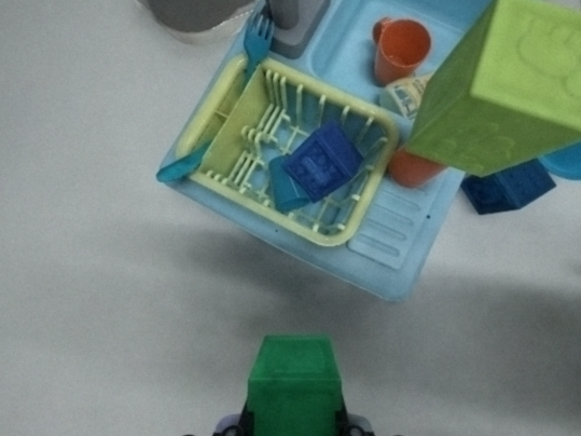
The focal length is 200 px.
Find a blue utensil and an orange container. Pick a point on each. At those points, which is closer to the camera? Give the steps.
Blue utensil: pixel (174, 174), depth ≈ 16.5 cm
Orange container: pixel (396, 44), depth ≈ 25.3 cm
Comparison: 16.5 < 25.3
Answer: blue utensil
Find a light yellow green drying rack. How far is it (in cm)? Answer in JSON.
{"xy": [256, 106], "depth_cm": 21.7}
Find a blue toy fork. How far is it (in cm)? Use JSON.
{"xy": [257, 52], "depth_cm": 19.0}
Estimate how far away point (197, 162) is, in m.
0.180
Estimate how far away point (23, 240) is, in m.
0.283
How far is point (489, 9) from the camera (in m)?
0.090
